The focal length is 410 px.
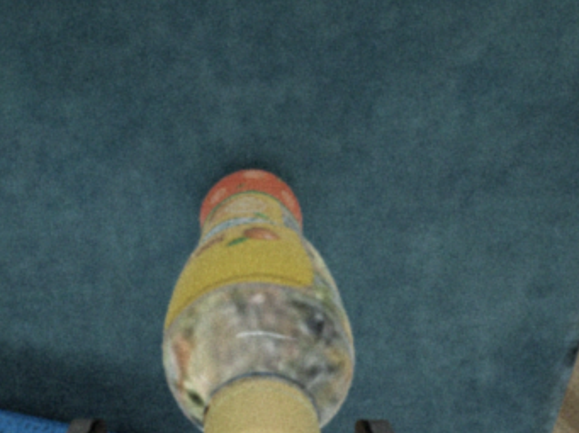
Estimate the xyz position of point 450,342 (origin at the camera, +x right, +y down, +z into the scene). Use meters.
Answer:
(0.130, 0.104, 0.354)

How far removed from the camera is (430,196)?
0.31 metres

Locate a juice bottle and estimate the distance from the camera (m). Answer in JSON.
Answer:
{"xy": [277, 291], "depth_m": 0.122}

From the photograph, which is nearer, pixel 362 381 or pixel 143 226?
pixel 143 226

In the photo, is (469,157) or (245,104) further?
(469,157)

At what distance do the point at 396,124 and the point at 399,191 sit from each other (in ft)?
0.15

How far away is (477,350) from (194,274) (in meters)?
0.30

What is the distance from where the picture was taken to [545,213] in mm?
327

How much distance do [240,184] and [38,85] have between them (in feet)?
0.50

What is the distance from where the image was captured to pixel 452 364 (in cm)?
36.1

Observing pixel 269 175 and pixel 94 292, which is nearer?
pixel 269 175

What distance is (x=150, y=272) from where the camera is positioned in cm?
30.8

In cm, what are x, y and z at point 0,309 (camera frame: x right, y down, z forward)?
(-23.5, 7.6, 30.3)

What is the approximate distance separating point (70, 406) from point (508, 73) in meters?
0.43

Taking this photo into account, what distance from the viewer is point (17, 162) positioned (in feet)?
0.90

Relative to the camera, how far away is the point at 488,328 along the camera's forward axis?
1.158 feet

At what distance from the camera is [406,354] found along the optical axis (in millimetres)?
353

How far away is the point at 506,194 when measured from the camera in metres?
0.32
